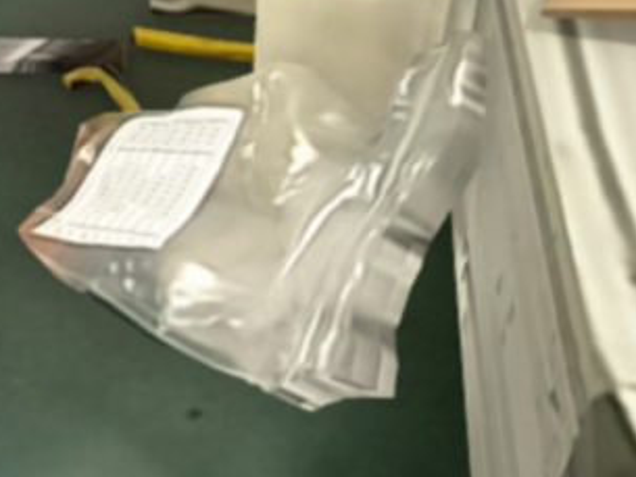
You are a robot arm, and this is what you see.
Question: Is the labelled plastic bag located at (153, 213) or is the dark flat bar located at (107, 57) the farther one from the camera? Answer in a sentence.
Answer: I think the dark flat bar.

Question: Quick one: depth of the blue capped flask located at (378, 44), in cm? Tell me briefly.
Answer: 41.7cm.

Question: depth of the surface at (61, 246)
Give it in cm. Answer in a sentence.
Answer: I'd say 40.4cm.

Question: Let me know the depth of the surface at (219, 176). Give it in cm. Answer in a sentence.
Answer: The surface at (219, 176) sits about 41.1cm away.

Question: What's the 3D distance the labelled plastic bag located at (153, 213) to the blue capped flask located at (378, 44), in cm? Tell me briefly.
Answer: Looks like 11.0cm.

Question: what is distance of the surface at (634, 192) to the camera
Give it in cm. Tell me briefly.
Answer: Looks like 27.3cm.

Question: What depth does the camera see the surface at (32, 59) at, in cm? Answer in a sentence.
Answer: The camera is 54.0cm from the surface at (32, 59).

